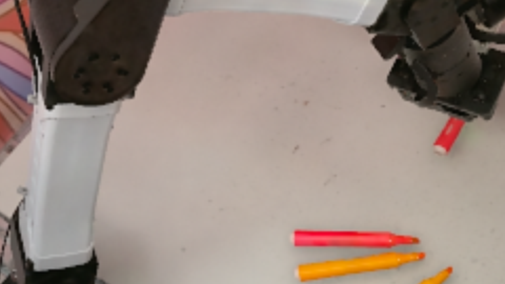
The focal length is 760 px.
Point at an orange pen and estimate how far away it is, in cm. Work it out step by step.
Position in the image: (409, 257)
Edge pixels: (294, 274), (424, 256)
Size in the image = sqrt((424 - 294)**2 + (274 - 256)**2) = 131 px
Real size ~ 12.2 cm
Distance = focal length * real size / size in the image = 760 * 12.2 / 131 = 70.8 cm
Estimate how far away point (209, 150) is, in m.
0.869
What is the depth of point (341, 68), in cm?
88.9
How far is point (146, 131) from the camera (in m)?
0.914
